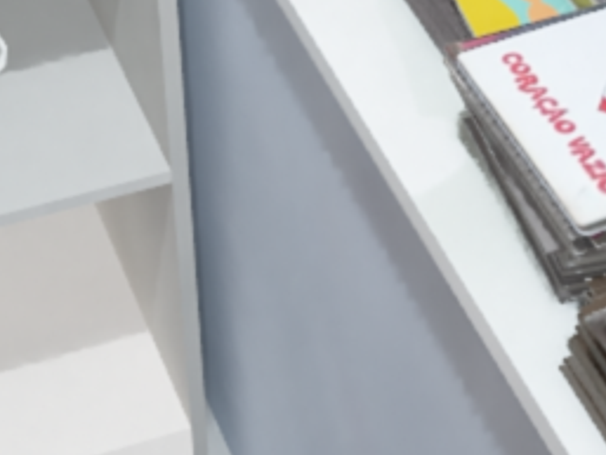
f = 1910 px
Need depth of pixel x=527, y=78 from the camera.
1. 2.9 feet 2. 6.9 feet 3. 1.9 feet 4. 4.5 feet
4. 4.5 feet
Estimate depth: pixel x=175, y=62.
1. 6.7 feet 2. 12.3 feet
1. 6.7 feet
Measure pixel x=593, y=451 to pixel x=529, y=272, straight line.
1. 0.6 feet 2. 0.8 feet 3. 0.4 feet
1. 0.6 feet
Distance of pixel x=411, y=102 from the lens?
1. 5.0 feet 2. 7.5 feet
1. 5.0 feet
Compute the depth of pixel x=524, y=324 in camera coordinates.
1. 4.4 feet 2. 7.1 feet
1. 4.4 feet
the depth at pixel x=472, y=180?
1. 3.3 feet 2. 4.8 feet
2. 4.8 feet
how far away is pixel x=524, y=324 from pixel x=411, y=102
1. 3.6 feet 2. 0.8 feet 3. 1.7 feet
2. 0.8 feet
